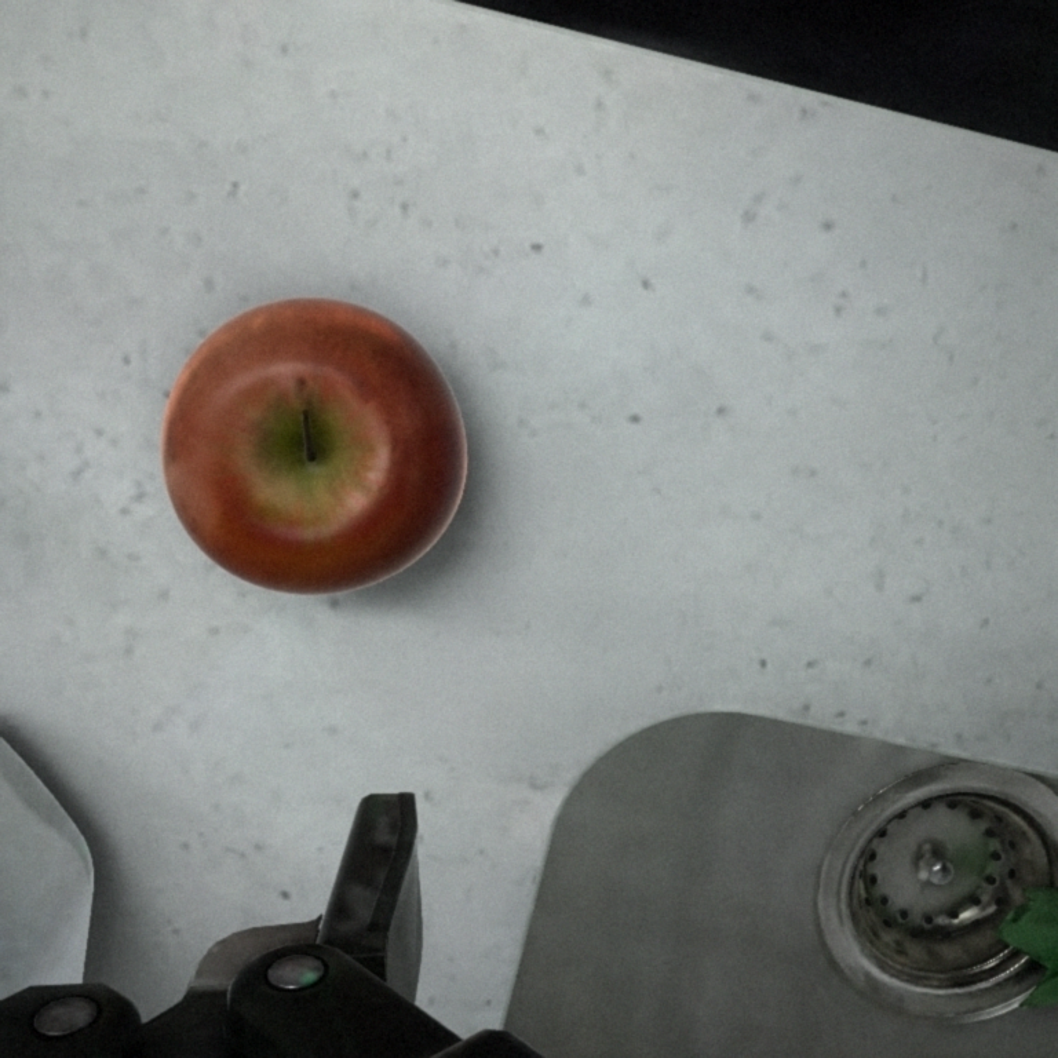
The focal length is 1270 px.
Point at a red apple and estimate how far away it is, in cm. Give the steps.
Location: (302, 504)
Opposite edges: (161, 446), (467, 446)
Span in the image = 467 - 161 = 306 px
True span: about 6.2 cm
Distance from the camera = focal length * true span / span in the image = 1270 * 6.2 / 306 = 25.7 cm
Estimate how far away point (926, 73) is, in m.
1.132
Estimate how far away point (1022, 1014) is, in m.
0.522
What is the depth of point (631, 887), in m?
0.504
